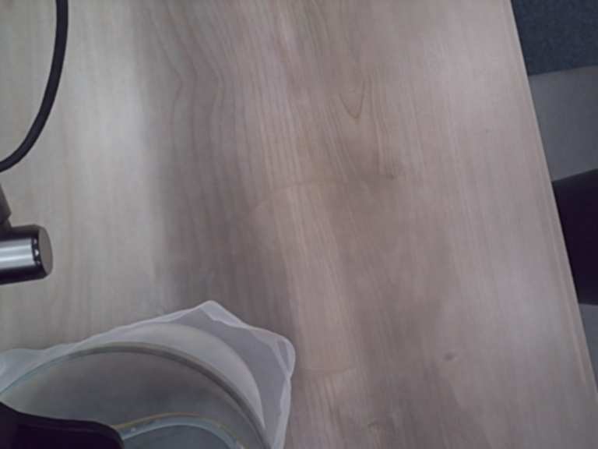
The distance from the camera to the point at 419,212 comes out to 14.3 in.
The distance from the camera to the point at 593,35 comes out to 40.9 in.
The distance from the camera to the point at 143,407 comes out to 7.0 in.
The distance from the camera to the point at 549,41 comes out to 40.5 in.
The distance from the camera to the point at 382,240 comes out to 14.2 in.
The distance from the camera to the point at 258,199 comes out to 13.9 in.
